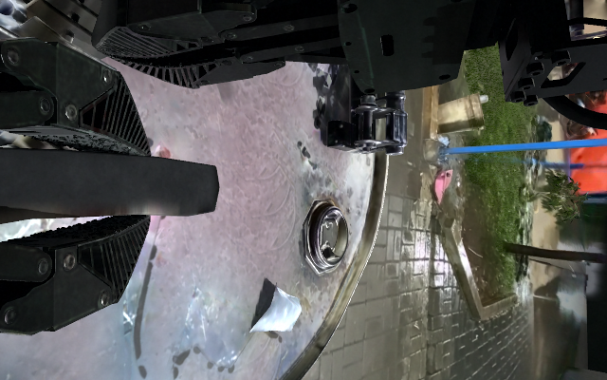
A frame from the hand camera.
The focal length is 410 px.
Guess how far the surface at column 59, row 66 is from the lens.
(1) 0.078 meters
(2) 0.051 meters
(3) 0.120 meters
3
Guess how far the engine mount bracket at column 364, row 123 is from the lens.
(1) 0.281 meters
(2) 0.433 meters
2
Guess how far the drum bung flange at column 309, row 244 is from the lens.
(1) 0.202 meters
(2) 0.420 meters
2
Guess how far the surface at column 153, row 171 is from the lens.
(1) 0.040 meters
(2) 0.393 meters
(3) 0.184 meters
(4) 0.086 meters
3
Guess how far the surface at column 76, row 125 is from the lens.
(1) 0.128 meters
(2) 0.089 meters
1
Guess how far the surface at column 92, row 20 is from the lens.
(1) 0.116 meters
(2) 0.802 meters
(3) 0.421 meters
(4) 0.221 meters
4
